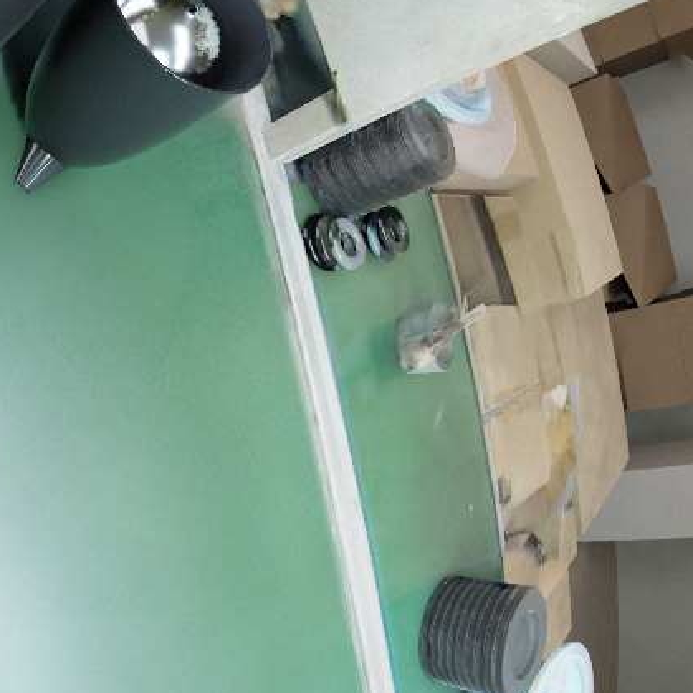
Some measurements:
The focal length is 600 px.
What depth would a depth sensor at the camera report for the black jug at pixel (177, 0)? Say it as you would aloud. Thirty-two centimetres.
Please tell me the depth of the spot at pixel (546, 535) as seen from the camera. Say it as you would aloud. One hundred thirty-four centimetres.
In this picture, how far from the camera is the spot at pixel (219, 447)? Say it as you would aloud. Fifty-two centimetres.
